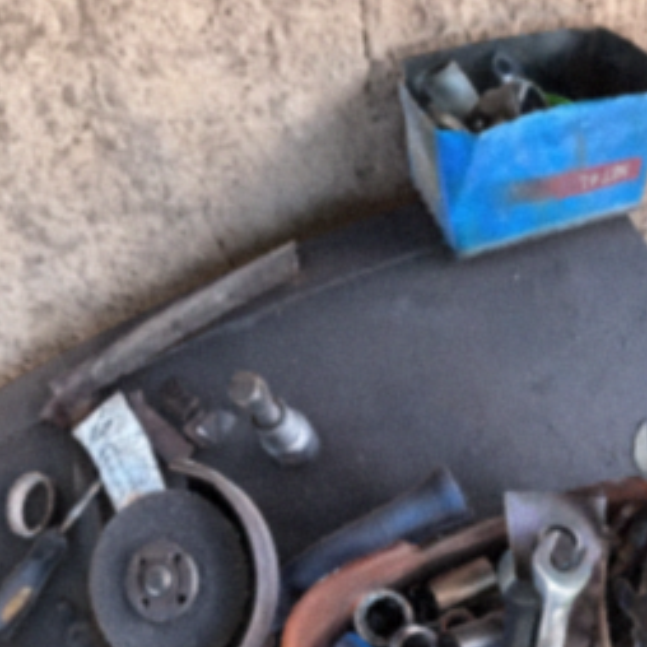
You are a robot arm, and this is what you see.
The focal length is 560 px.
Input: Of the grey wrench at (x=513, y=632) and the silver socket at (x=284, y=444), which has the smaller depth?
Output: Checking the grey wrench at (x=513, y=632) against the silver socket at (x=284, y=444), the one with less depth is the grey wrench.
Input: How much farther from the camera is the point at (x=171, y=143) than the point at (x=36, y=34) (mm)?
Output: From the camera, the point at (x=171, y=143) is more distant than the point at (x=36, y=34) by 108mm.
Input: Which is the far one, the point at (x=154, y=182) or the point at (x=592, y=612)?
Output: Out of the point at (x=154, y=182) and the point at (x=592, y=612), the one further from the camera is the point at (x=154, y=182).
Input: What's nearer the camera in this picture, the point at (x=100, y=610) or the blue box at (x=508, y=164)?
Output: When the point at (x=100, y=610) and the blue box at (x=508, y=164) are compared by distance to the camera, the closer is the point at (x=100, y=610).
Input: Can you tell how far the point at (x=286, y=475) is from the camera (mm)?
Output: The z-distance from the camera to the point at (x=286, y=475) is 382mm.
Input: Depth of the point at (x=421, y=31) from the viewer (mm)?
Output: From the viewpoint of this photo, the point at (x=421, y=31) is 385mm away.
